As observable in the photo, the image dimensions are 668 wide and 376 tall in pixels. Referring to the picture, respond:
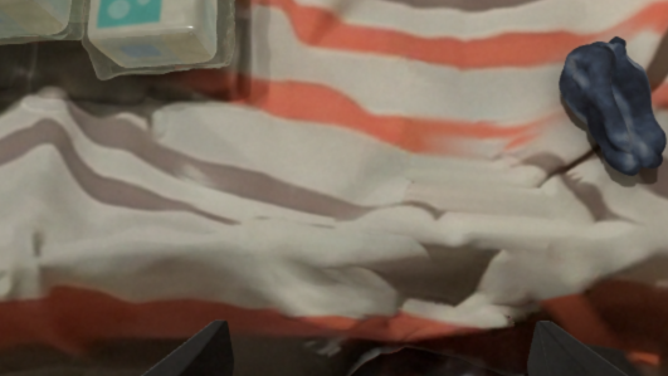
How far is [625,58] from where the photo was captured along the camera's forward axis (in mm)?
250

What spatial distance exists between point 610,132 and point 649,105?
0.080 ft

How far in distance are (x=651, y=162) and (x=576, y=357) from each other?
20.5 centimetres

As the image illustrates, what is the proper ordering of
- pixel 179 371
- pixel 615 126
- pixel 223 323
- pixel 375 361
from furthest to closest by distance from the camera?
pixel 375 361, pixel 615 126, pixel 223 323, pixel 179 371

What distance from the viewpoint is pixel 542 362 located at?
0.327ft

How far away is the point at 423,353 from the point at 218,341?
231 mm

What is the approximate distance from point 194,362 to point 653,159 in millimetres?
248

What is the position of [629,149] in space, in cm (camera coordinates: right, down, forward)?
(14.8, -1.9, 24.6)

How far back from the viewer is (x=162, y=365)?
88 mm

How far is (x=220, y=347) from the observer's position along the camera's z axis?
0.11 meters

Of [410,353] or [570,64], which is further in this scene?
[410,353]

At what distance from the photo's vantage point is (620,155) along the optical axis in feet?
0.82

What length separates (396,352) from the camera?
1.020 ft

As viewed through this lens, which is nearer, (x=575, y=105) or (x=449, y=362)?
(x=575, y=105)

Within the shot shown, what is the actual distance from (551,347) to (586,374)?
0.01m

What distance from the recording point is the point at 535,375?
0.10m

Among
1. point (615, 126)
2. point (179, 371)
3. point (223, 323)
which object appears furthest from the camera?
point (615, 126)

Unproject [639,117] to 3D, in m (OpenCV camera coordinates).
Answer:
(0.154, -0.035, 0.248)

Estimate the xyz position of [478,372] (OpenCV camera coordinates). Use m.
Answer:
(0.090, 0.115, 0.306)

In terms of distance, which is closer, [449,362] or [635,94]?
[635,94]

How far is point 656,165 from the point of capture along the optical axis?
25.0 centimetres

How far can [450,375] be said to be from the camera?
297mm
